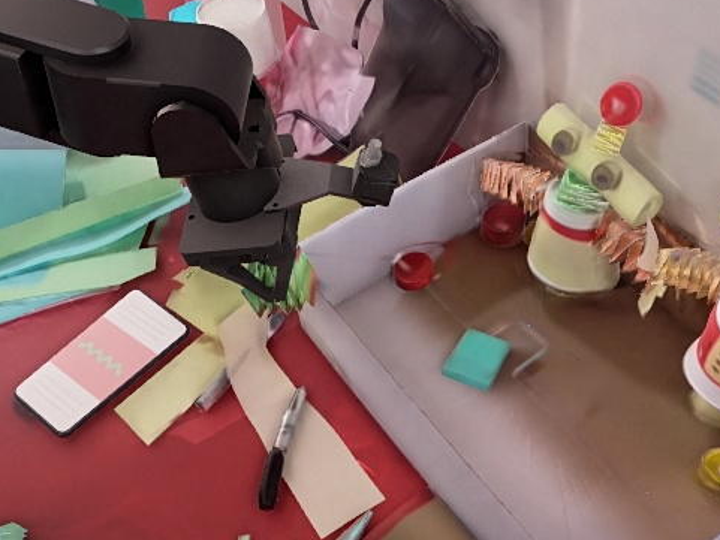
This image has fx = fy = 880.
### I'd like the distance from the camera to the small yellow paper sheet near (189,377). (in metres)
approximately 0.745 m

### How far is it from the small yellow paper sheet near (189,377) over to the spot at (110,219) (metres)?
approximately 0.221 m

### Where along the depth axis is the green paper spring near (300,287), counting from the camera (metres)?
approximately 0.623 m

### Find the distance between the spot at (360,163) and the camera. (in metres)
approximately 0.542 m

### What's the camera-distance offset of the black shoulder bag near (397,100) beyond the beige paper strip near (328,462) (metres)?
approximately 0.178 m

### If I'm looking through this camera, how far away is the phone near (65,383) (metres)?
approximately 0.744 m

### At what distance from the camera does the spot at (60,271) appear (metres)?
approximately 0.836 m

